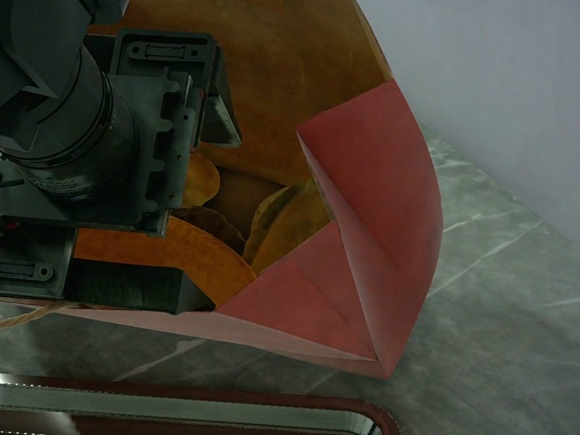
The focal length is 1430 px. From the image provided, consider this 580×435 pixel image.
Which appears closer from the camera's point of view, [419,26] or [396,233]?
[396,233]

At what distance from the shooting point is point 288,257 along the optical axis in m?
0.68

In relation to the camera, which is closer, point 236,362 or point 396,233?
point 396,233

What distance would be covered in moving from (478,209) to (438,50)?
139mm

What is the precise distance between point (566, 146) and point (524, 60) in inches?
2.75

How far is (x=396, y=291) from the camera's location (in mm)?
882

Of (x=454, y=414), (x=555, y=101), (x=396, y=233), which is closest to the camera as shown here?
(x=396, y=233)

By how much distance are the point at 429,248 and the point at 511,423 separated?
12.3cm

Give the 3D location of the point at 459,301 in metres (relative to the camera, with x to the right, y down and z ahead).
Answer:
(0.118, 0.059, 0.994)

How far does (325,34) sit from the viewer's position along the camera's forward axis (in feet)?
2.54

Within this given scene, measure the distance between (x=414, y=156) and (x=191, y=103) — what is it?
0.17 meters

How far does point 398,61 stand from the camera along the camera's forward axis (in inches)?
46.49

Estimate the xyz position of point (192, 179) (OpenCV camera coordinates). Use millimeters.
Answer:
(-65, -25, 948)

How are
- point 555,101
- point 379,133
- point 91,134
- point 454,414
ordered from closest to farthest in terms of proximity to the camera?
point 91,134 < point 379,133 < point 454,414 < point 555,101

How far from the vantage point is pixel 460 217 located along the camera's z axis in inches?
41.93

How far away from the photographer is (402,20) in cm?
115.6

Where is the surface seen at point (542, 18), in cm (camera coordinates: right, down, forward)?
(17.7, -13.9, 99.6)

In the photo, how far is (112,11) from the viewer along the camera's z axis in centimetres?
60.3

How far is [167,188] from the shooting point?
2.162ft

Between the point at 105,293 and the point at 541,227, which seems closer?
the point at 105,293

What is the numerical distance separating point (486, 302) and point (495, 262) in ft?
0.14

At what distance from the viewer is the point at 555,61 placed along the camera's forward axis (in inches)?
39.43
